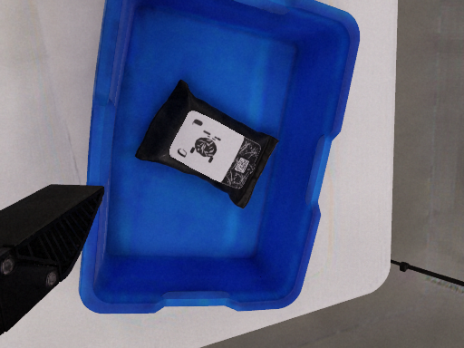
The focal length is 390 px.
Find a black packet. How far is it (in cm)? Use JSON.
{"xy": [202, 141], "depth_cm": 39.9}
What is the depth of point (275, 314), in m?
0.54
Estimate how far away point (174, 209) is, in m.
0.45
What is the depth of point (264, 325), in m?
0.53
